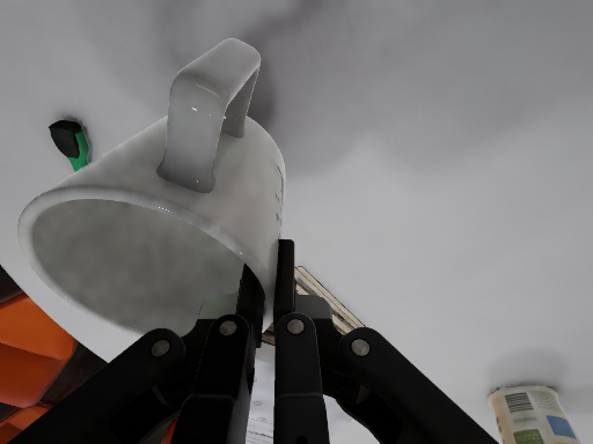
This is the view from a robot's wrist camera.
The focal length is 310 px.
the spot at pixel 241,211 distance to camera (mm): 105
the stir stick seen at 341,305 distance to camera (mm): 316
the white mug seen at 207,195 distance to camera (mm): 98
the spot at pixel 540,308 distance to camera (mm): 289
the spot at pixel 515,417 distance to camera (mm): 352
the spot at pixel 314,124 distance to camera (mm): 206
